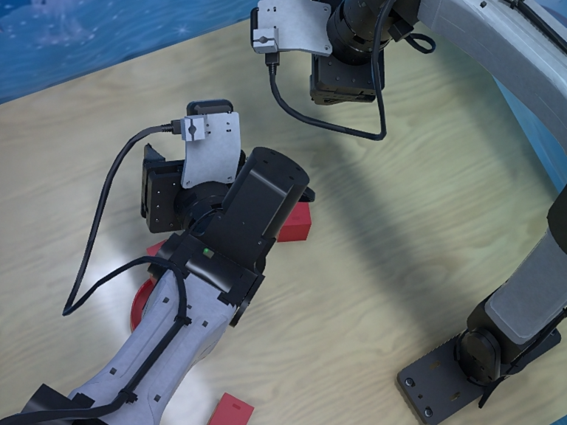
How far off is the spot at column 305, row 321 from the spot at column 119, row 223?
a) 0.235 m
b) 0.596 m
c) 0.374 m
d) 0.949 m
a
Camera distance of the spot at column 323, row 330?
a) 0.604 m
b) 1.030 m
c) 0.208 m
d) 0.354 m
b
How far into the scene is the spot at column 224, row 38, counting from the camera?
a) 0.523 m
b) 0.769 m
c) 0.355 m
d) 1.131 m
d
